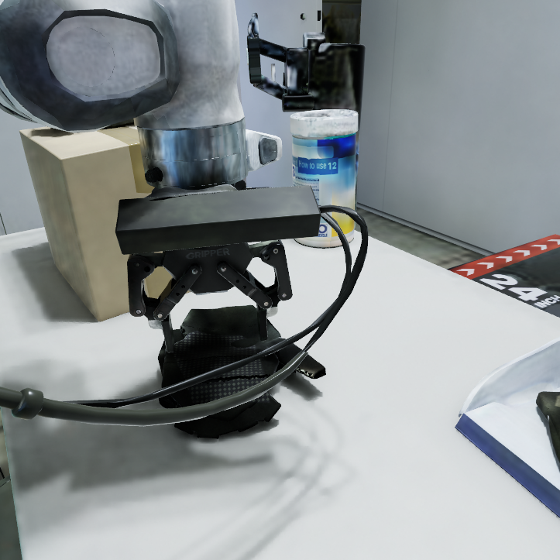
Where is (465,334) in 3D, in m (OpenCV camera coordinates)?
(0.218, 0.064, 0.562)

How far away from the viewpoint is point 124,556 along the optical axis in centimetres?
33.1

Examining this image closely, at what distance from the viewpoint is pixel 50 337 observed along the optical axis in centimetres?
58.6

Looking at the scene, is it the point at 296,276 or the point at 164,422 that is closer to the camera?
the point at 164,422

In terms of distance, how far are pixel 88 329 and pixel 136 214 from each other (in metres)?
0.328

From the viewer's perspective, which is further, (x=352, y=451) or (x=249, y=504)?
(x=352, y=451)

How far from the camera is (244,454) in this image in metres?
0.409

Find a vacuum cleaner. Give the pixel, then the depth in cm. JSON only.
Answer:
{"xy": [317, 77], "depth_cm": 91.5}

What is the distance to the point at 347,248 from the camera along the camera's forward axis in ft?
1.242

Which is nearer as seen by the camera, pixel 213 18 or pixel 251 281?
pixel 213 18

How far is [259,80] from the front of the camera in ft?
2.873

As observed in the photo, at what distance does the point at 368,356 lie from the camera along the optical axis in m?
0.529

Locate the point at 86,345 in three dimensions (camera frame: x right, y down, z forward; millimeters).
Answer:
(-232, 78, 568)

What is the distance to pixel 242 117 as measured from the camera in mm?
378

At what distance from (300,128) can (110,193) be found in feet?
1.040

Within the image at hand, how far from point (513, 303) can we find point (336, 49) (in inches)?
22.19

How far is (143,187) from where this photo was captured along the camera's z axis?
1.919ft

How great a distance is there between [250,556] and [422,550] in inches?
4.66
